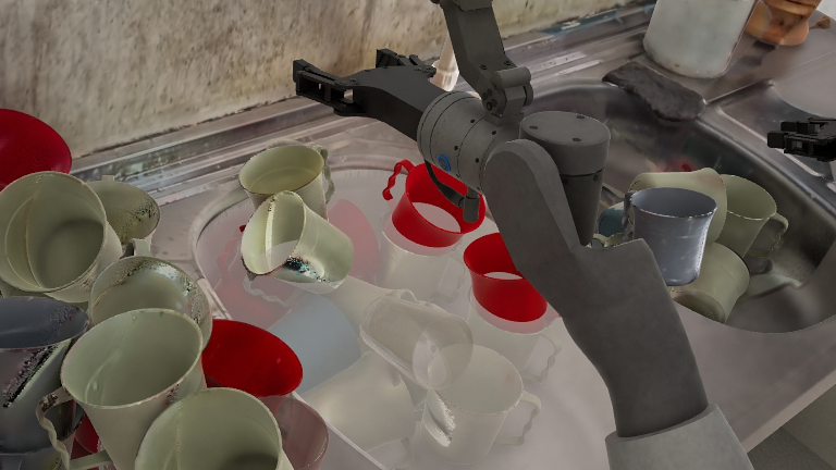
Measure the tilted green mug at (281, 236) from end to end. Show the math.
Actual size ≈ 10.0 cm
Edge pixels: (243, 236), (348, 236)
Apparent size = 348 - 243 = 105 px
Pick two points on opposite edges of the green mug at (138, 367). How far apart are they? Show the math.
Actual size ≈ 11.4 cm
Edge pixels: (60, 454), (186, 314)
Apparent size = sqrt((186 - 60)^2 + (454 - 314)^2) = 188 px
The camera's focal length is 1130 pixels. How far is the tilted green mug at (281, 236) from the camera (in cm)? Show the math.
Depth = focal length * actual size / apparent size = 1130 * 10.0 / 105 = 107.6 cm
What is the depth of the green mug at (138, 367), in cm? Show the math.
Depth = focal length * actual size / apparent size = 1130 * 11.4 / 188 = 68.5 cm
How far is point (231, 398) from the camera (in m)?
0.675
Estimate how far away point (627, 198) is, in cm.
121.2
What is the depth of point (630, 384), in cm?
69.7
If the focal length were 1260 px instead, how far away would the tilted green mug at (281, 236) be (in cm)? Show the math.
Depth = focal length * actual size / apparent size = 1260 * 10.0 / 105 = 120.0 cm
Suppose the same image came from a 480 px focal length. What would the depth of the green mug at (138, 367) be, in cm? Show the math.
Depth = focal length * actual size / apparent size = 480 * 11.4 / 188 = 29.1 cm
